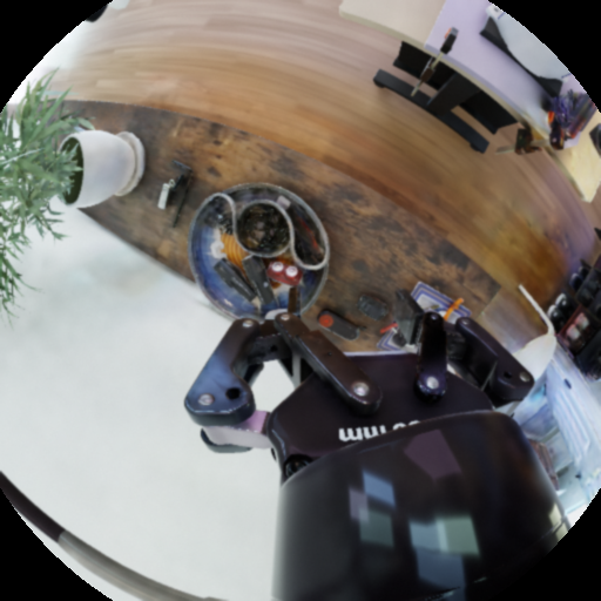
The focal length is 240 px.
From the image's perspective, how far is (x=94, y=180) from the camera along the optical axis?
0.306m

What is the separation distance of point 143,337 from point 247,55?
136.0 centimetres

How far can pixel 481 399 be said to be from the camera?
6.6 cm

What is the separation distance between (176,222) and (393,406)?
1.771 feet

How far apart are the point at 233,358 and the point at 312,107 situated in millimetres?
1205

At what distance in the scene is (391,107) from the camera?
80.3cm

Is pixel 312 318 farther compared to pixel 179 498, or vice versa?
pixel 312 318

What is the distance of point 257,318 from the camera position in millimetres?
498

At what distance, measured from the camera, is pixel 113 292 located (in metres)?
0.392

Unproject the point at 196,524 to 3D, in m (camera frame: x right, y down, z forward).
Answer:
(-0.126, 0.271, 0.187)

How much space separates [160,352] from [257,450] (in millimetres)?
224

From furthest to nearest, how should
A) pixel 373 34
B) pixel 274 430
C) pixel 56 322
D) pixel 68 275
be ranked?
pixel 373 34 → pixel 68 275 → pixel 56 322 → pixel 274 430

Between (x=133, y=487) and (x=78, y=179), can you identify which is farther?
(x=78, y=179)

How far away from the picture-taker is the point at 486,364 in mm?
92

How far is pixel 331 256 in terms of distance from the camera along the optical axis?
1.453 ft

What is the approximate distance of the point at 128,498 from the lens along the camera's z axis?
17.0cm

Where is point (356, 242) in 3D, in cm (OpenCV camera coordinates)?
(10.0, -10.4, 42.1)

